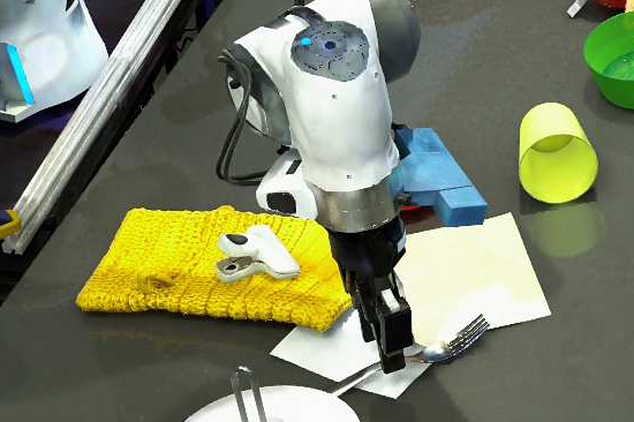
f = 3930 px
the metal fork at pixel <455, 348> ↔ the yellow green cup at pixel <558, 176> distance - 27 cm
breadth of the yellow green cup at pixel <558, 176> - 8 cm
